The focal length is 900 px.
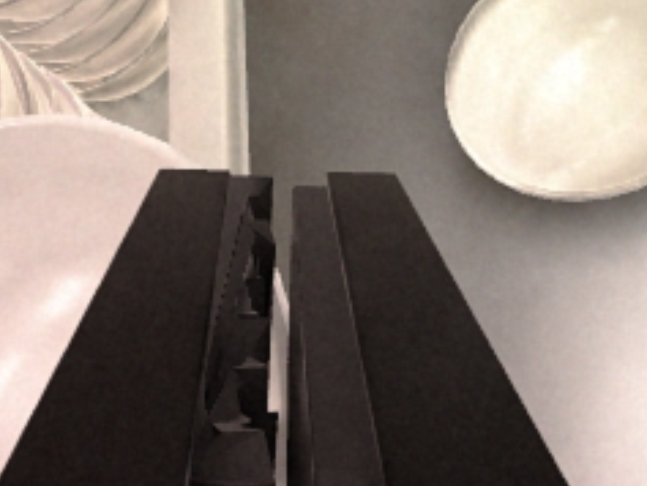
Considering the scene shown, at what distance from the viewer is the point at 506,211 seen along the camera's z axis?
268 mm

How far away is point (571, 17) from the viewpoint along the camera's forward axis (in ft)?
0.873

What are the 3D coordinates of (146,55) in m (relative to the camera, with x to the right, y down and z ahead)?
(-0.053, -0.056, 0.273)

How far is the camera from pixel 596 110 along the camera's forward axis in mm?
261

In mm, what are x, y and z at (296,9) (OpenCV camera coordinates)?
(-10, -80, 317)

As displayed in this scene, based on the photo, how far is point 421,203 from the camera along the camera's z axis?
27.8cm

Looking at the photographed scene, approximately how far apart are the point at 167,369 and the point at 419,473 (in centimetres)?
1.5

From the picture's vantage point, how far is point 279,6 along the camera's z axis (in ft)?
1.049

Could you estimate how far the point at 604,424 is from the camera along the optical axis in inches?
9.43

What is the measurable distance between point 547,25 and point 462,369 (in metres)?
0.238

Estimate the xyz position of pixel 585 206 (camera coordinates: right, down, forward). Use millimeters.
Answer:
(75, -10, 260)

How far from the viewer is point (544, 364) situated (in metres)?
0.250

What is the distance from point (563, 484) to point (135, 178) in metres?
0.079

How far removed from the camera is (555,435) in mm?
243

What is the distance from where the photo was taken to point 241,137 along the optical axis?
19.3 centimetres
